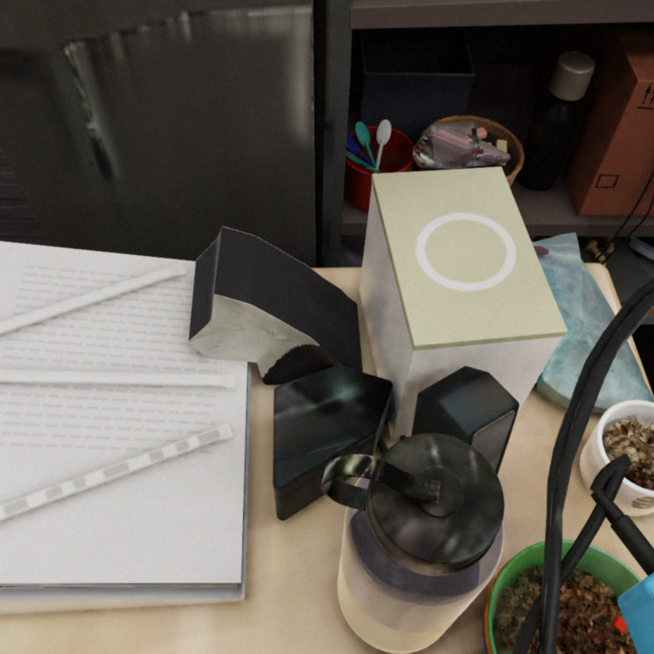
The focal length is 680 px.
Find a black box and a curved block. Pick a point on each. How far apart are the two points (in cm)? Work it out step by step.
Black box: at (316, 432), depth ≈ 51.3 cm
Curved block: at (307, 326), depth ≈ 55.6 cm
Gap across the image ≈ 7.9 cm
Depth gap = 55.6 - 51.3 = 4.3 cm
Distance = √(gap across the image² + depth gap²) = √(7.9² + 4.3²) = 9.0 cm
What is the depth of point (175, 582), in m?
0.470
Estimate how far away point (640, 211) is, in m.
1.053
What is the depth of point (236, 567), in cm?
48.5
